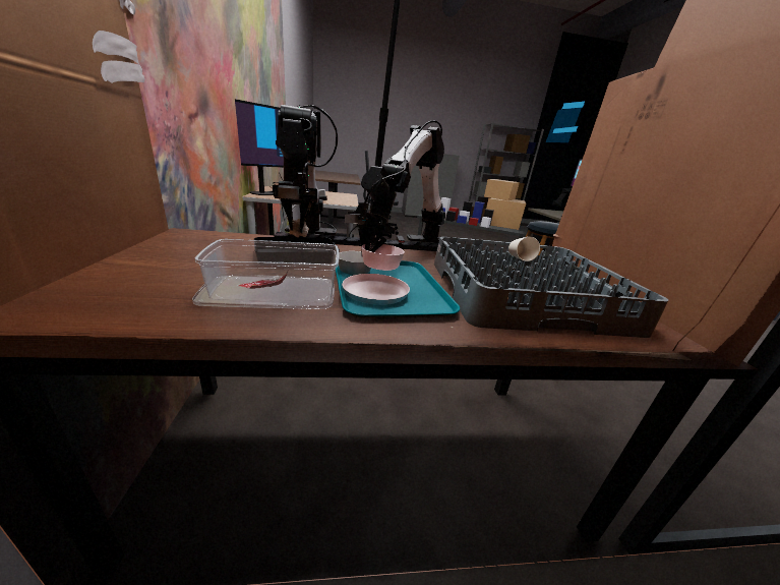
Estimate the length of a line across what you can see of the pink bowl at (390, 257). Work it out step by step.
True size ≈ 10.6 cm
Edge pixels: (363, 257), (402, 257)
Apparent size = 402 - 363 = 39 px
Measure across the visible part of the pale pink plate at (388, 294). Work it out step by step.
True size ≈ 18.2 cm
Edge pixels: (343, 289), (409, 289)
Apparent size = 409 - 343 = 66 px
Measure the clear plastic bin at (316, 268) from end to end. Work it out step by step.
True size ≈ 29.5 cm
Edge pixels: (200, 269), (335, 271)
Apparent size = √((335 - 200)² + (271 - 269)²) = 135 px
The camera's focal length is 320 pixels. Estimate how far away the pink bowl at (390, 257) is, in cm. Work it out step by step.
Distance from the camera = focal length · true size / apparent size = 320 · 10.6 / 39 = 87.0 cm
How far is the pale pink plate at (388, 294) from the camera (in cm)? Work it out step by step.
Distance from the camera = focal length · true size / apparent size = 320 · 18.2 / 66 = 88.2 cm
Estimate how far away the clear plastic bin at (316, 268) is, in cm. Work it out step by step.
Distance from the camera = focal length · true size / apparent size = 320 · 29.5 / 135 = 69.9 cm
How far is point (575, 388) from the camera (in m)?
1.836
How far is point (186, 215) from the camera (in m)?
1.389
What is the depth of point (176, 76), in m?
1.265
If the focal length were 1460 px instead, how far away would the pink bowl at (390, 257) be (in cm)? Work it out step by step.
Distance from the camera = focal length · true size / apparent size = 1460 · 10.6 / 39 = 396.8 cm
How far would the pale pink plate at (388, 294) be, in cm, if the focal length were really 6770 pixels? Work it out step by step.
Distance from the camera = focal length · true size / apparent size = 6770 · 18.2 / 66 = 1866.9 cm
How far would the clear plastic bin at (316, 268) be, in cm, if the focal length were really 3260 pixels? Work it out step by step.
Distance from the camera = focal length · true size / apparent size = 3260 · 29.5 / 135 = 712.4 cm
